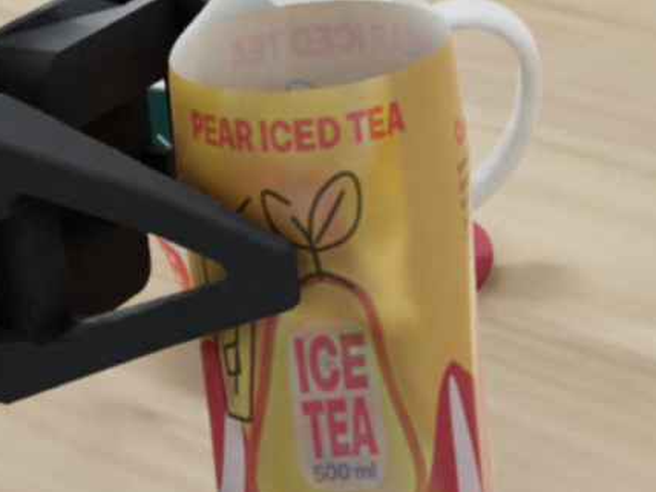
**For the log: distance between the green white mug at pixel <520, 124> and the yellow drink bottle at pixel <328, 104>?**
244 mm

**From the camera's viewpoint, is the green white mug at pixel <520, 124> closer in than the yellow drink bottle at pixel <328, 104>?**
no

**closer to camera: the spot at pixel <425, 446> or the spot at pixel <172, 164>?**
the spot at pixel <425, 446>

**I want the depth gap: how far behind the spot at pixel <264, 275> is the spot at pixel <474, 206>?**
239 mm

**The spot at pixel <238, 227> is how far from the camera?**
565 mm

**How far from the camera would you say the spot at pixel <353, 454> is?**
589 mm

